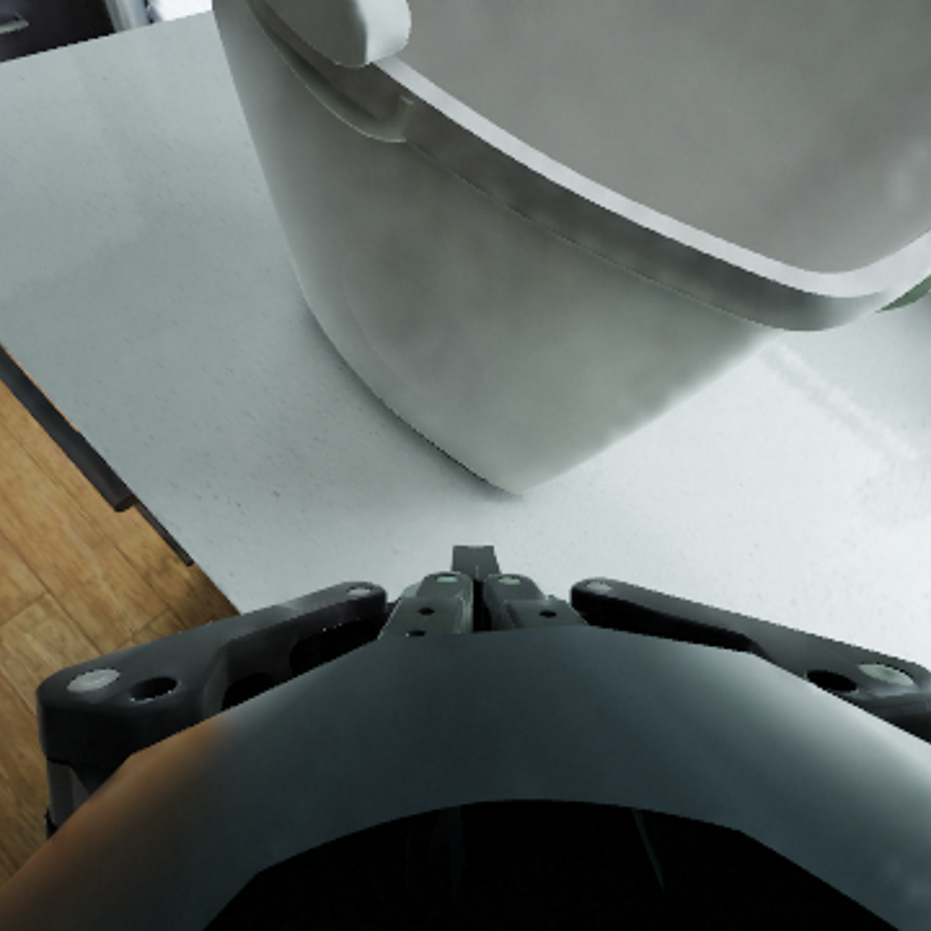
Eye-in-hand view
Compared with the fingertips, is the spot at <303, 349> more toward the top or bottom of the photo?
Top

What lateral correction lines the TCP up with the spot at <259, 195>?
Left by 140 mm

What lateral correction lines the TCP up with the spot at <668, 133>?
Right by 100 mm

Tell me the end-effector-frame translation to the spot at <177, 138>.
Left by 200 mm, up by 246 mm, forward by 214 mm

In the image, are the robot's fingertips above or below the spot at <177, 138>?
Below

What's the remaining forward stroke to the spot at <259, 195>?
Around 203 mm

